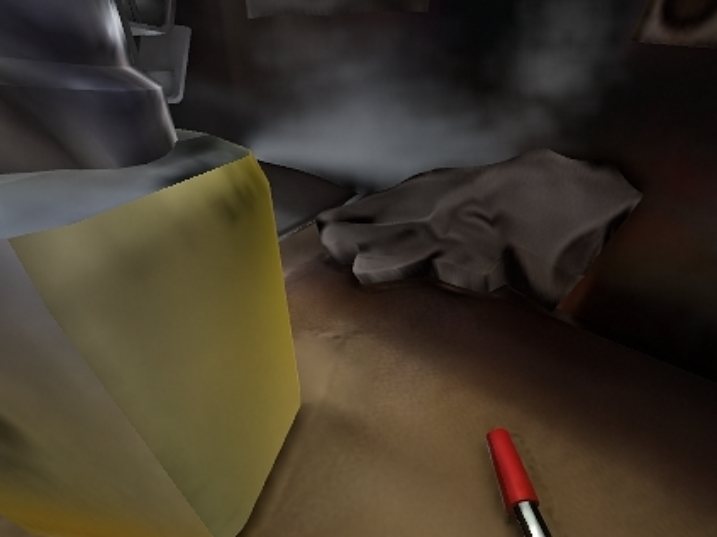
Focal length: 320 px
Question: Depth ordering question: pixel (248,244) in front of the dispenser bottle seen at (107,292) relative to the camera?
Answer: No.

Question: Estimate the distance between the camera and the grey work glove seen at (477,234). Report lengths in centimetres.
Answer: 17.1

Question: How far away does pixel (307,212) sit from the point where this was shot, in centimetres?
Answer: 20.9

